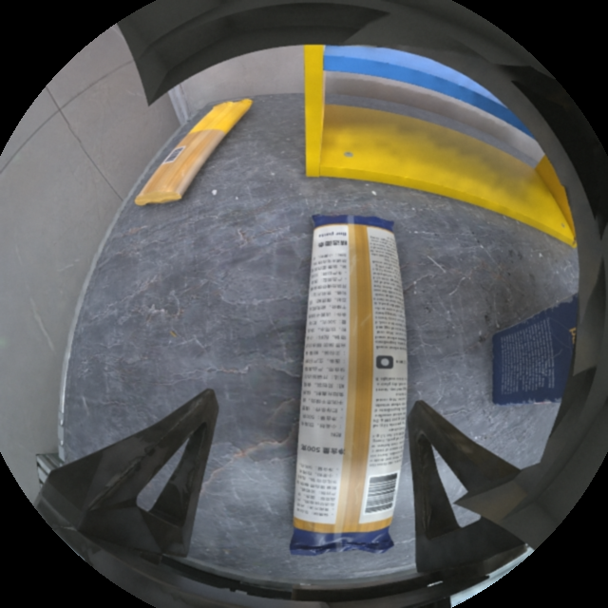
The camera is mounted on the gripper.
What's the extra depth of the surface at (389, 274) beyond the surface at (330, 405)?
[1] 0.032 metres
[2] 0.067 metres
[1] 0.032 metres
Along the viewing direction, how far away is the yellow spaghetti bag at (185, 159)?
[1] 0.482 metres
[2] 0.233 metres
[2] 0.233 metres
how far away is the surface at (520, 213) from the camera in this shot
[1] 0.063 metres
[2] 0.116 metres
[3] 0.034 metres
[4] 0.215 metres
[4] 0.215 metres
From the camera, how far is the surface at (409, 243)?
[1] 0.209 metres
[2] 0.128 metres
[1] 0.209 metres
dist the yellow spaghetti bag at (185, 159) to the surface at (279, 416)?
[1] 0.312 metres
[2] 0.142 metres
[1] 0.312 metres
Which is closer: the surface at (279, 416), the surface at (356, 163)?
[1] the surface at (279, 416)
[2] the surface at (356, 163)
[1] the surface at (279, 416)
